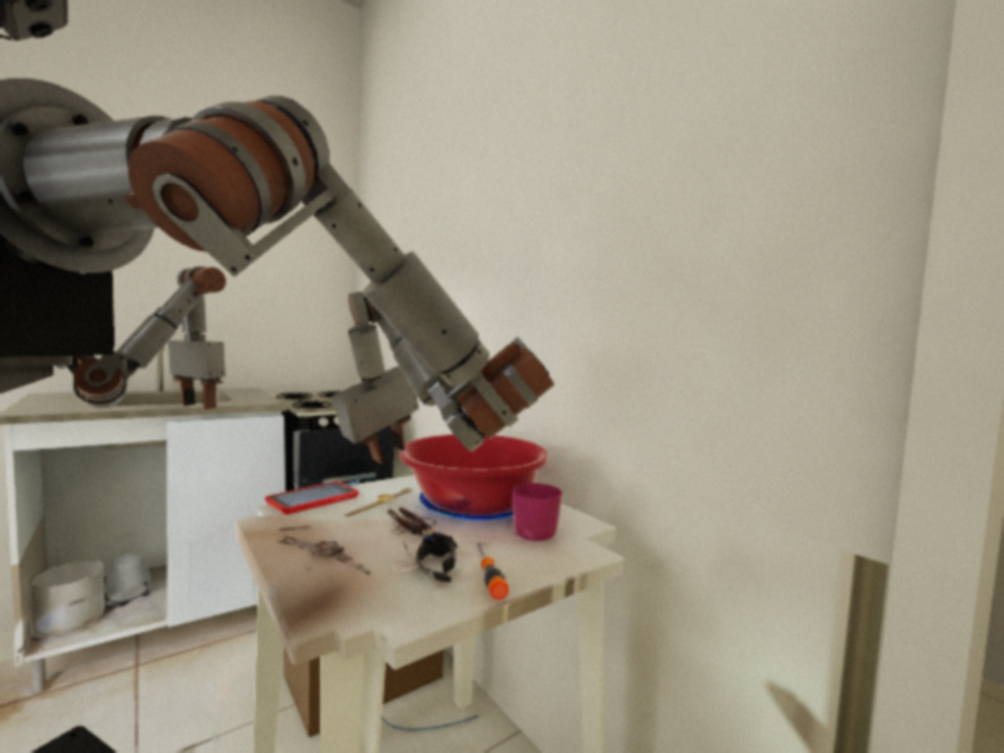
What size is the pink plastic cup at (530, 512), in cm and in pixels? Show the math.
Actual size ≈ 9.3 cm
Edges: (513, 512), (560, 512)
Apparent size = 560 − 513 = 47 px
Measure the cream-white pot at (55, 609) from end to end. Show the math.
Actual size ≈ 23.4 cm
Edges: (66, 563), (70, 631)
Apparent size = √((70 − 66)² + (631 − 563)²) = 68 px
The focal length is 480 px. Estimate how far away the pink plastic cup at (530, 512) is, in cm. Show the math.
Depth = focal length × actual size ÷ apparent size = 480 × 9.3 ÷ 47 = 95.0 cm
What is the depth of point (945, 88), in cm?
63.8
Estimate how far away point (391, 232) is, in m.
2.033
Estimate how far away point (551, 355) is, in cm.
125.9
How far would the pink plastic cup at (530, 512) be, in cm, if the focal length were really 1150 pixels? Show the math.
Depth = focal length × actual size ÷ apparent size = 1150 × 9.3 ÷ 47 = 227.6 cm
